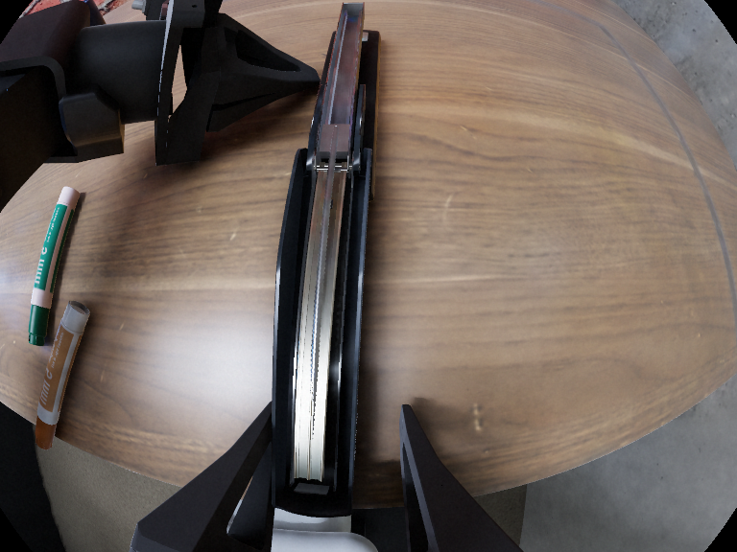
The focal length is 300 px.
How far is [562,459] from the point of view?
0.372 feet

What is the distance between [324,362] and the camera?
99mm

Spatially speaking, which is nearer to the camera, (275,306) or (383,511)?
(275,306)

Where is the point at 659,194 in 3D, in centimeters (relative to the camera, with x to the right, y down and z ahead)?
(23.8, -6.7, 15.6)

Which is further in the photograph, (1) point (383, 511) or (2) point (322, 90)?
(1) point (383, 511)

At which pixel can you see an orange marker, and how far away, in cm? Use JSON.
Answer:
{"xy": [59, 357], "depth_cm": 10.9}

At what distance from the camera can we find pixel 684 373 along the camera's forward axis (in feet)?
0.396

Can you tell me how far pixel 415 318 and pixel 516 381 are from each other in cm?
5.9

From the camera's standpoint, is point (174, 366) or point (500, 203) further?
point (500, 203)

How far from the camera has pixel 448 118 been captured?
0.163m

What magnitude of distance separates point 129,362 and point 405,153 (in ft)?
0.641

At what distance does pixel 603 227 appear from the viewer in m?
0.146

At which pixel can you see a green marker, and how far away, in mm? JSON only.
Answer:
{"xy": [44, 293], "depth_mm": 122}

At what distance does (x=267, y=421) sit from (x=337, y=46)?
0.636 feet

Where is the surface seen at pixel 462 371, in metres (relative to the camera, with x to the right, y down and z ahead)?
(0.042, 0.043, 0.127)

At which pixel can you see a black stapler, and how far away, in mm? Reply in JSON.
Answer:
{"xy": [302, 314], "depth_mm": 104}

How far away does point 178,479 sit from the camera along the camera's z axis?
0.361 ft

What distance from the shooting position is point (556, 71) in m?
0.185

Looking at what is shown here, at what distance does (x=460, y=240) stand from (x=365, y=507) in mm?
138

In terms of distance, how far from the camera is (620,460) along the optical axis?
0.434 m
